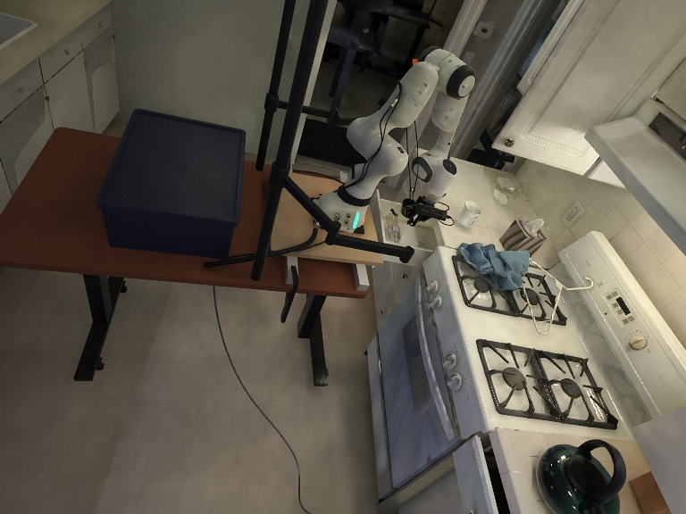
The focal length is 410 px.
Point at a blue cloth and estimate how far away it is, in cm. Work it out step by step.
Position in the image: (496, 261)
Edges: (467, 261), (526, 272)
Span in the image = sqrt((526 - 467)^2 + (272 - 261)^2) = 60 px
Actual span: about 22.9 cm
Depth = focal length * actual span / span in the image = 410 * 22.9 / 60 = 156.5 cm
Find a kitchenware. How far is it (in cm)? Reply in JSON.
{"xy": [576, 469], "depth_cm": 104.4}
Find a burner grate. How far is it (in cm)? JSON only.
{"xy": [480, 346], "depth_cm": 137.5}
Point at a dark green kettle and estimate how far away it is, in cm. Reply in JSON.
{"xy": [564, 499], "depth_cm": 101.4}
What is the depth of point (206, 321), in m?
2.176
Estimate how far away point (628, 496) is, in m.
1.153
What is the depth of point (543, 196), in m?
2.113
